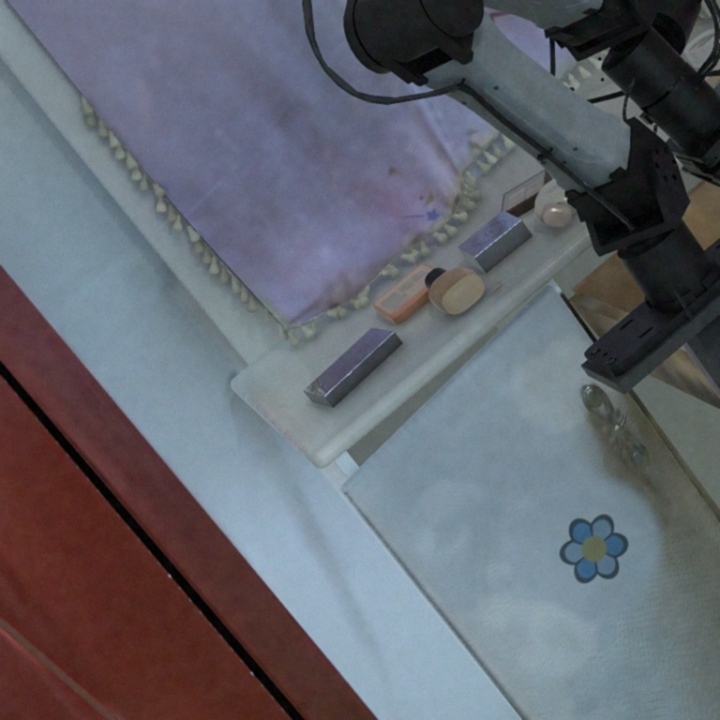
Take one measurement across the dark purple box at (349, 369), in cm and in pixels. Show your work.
Physical span ≈ 11.1 cm
Opposite edges: (314, 403), (392, 330)
Span in the image = √((392 − 314)² + (403 − 330)²) = 107 px
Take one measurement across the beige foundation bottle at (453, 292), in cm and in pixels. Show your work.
Physical span ≈ 5.3 cm
Opposite edges: (438, 308), (474, 271)
Span in the image = √((474 − 438)² + (308 − 271)²) = 52 px
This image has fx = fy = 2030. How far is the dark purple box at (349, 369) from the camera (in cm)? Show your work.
Depth = focal length × physical span / span in the image = 2030 × 11.1 / 107 = 210.6 cm
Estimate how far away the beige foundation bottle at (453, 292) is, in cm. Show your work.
Depth = focal length × physical span / span in the image = 2030 × 5.3 / 52 = 206.9 cm
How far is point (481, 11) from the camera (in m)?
1.543
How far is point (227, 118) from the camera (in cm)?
224.2
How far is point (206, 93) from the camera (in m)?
2.239
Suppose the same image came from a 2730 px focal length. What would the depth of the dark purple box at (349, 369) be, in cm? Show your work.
Depth = focal length × physical span / span in the image = 2730 × 11.1 / 107 = 283.2 cm
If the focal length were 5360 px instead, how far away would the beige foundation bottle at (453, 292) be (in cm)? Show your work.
Depth = focal length × physical span / span in the image = 5360 × 5.3 / 52 = 546.3 cm
